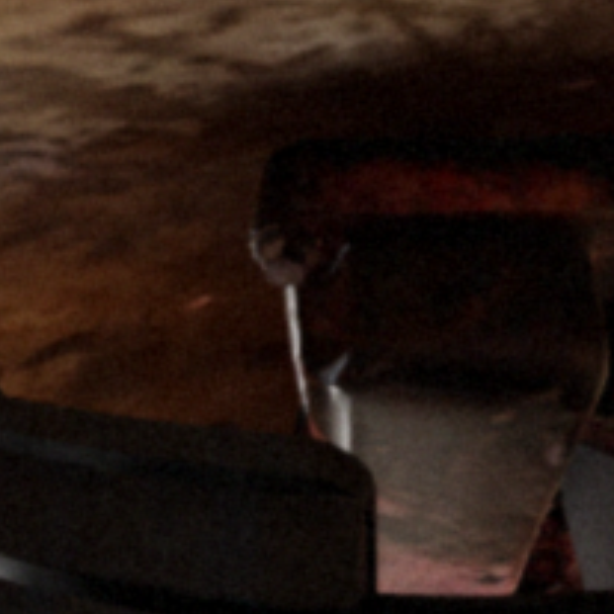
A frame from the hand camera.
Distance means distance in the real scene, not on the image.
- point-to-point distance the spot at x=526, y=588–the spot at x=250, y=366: 18.1 centimetres
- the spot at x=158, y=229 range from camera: 24.1 centimetres
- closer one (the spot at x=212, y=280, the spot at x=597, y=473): The spot at x=597, y=473
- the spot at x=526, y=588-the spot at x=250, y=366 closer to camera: The spot at x=526, y=588
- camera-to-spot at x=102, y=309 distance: 27.6 centimetres
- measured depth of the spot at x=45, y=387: 29.2 centimetres
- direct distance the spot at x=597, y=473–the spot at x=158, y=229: 16.7 centimetres
